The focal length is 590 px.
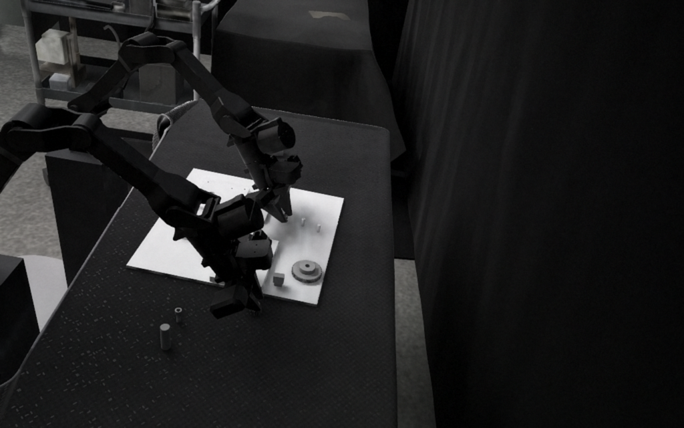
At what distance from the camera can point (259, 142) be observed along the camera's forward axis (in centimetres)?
122.6

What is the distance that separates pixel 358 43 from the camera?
246.9 cm

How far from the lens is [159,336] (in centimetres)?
103.4

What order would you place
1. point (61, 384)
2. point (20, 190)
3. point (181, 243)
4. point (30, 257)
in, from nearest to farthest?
1. point (61, 384)
2. point (181, 243)
3. point (30, 257)
4. point (20, 190)

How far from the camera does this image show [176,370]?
0.98 meters

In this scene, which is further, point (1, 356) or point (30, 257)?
point (30, 257)

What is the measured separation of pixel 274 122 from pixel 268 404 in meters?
0.56

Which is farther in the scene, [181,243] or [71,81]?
[71,81]

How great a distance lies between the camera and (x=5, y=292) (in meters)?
1.10

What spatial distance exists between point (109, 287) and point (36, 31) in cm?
166.1

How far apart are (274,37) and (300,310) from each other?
159.2 centimetres

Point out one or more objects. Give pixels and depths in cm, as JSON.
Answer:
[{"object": "large grey gear", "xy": [308, 269], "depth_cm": 119.0}]

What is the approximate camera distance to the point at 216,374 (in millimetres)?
987

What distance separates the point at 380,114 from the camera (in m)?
2.52

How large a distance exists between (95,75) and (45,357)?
192.2cm

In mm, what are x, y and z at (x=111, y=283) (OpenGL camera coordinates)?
(-441, -132, -1121)

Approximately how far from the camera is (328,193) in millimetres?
1475

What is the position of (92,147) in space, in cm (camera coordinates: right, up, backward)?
(-38.1, 10.1, -89.6)
